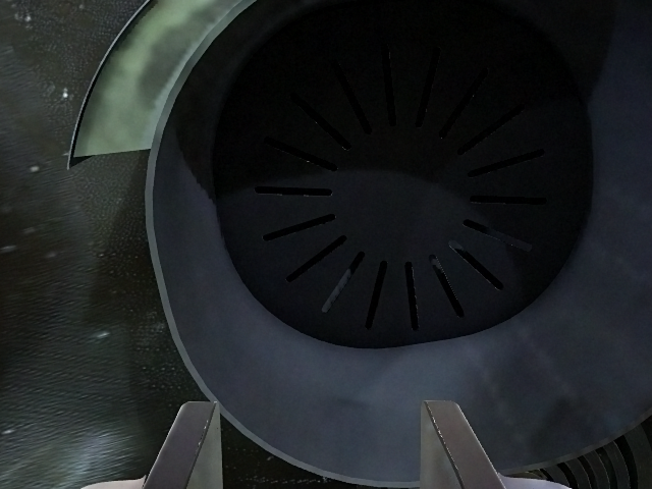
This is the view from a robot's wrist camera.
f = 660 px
The depth at pixel column 58, row 252 is 380 mm.
Between the dark round container at column 403, row 219 and pixel column 114, row 129, the one closer to the camera is pixel column 114, row 129.
Depth comparison of pixel column 418, row 265 and pixel column 7, row 465: the farther is pixel column 7, row 465.
The nearer to the camera, of pixel column 286, row 343 and pixel column 22, row 319, is pixel column 286, row 343.
Pixel column 412, row 256 lies at roughly 348 mm from the camera.
